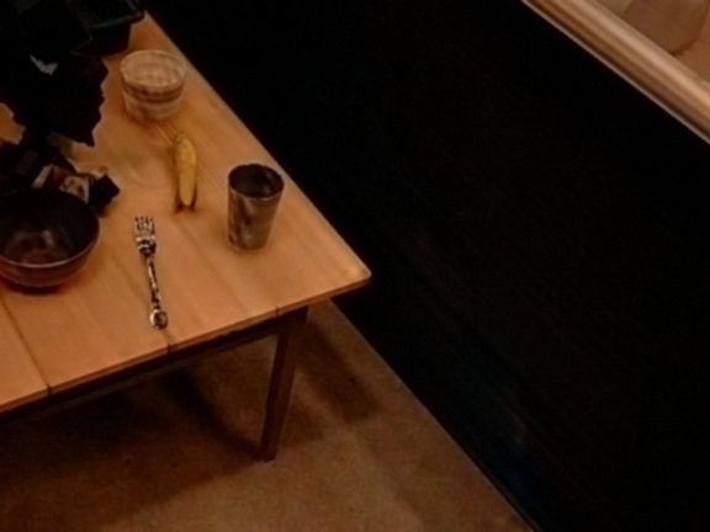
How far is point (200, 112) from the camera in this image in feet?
5.383

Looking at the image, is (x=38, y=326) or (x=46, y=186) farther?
(x=46, y=186)

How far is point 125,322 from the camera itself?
1315 mm

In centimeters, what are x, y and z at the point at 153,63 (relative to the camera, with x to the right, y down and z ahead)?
(-30.0, -30.2, 161.9)

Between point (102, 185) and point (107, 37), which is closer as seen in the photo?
point (102, 185)

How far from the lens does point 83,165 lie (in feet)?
4.726

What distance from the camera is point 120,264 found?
138.4 centimetres

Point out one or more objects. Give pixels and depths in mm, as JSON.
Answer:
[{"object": "metal fork", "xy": [158, 318], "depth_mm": 1325}, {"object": "dark bowl", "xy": [31, 227], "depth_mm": 1379}, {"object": "cup", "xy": [250, 184], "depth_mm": 1427}, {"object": "whitish round container", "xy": [164, 83], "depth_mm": 1637}, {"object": "yellow banana", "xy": [186, 153], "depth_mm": 1515}]

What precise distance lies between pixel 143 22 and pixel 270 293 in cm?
63.7

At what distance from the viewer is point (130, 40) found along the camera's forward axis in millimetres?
1748

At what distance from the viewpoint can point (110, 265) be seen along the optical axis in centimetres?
137.9

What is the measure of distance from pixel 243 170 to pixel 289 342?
10.82 inches

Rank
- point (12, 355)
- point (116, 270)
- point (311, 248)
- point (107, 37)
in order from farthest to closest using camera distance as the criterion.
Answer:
1. point (107, 37)
2. point (311, 248)
3. point (116, 270)
4. point (12, 355)

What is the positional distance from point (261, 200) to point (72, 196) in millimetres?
238

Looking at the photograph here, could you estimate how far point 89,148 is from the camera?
1537mm

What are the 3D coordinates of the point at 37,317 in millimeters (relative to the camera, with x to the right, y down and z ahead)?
(-379, 61, 1297)

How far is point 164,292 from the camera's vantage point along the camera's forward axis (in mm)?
1362

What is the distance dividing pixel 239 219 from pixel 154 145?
0.252 metres
